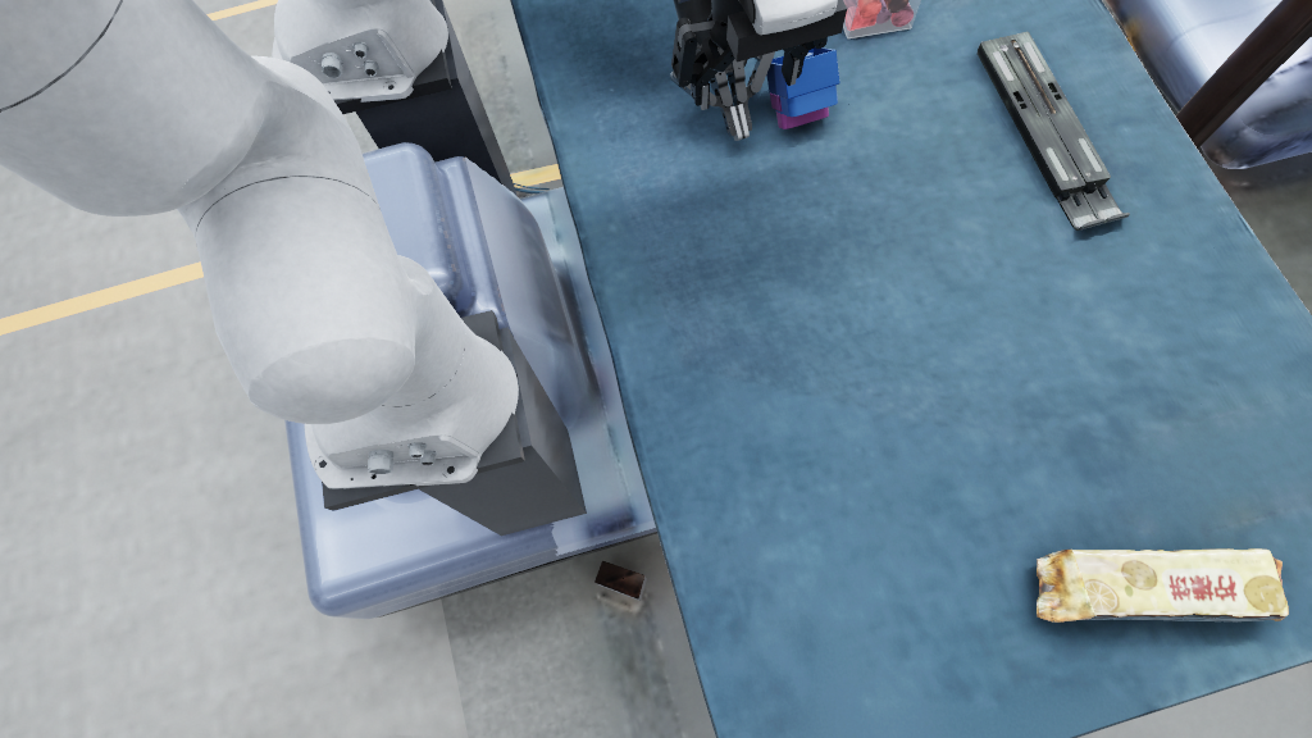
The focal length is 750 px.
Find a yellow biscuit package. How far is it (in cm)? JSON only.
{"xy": [1242, 588], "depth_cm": 65.1}
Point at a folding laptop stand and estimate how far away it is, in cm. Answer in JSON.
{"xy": [1074, 147], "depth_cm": 85.5}
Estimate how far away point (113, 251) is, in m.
1.79
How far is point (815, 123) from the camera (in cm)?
90.3
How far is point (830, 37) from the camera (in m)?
0.95
